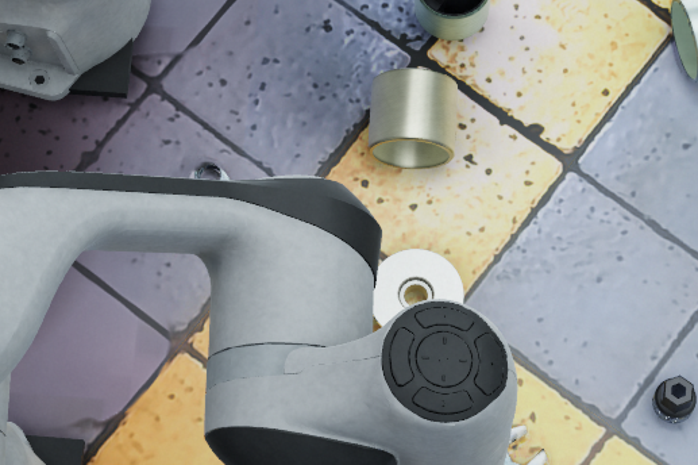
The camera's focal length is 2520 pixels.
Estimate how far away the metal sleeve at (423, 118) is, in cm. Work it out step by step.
Actual size ≈ 6.9 cm
Opposite edges: (370, 116), (456, 120)
Apparent size = sqrt((456 - 370)^2 + (120 - 116)^2) = 86 px
Distance = focal length * actual size / apparent size = 2520 * 6.9 / 86 = 202.2 cm
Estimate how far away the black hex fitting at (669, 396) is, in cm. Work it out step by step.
Actual size ≈ 3.3 cm
Opposite edges: (657, 387), (692, 412)
Apparent size = sqrt((692 - 657)^2 + (412 - 387)^2) = 43 px
Distance = focal length * actual size / apparent size = 2520 * 3.3 / 43 = 193.4 cm
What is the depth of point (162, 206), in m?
1.413
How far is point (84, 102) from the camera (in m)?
2.066
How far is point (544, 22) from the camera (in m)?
2.083
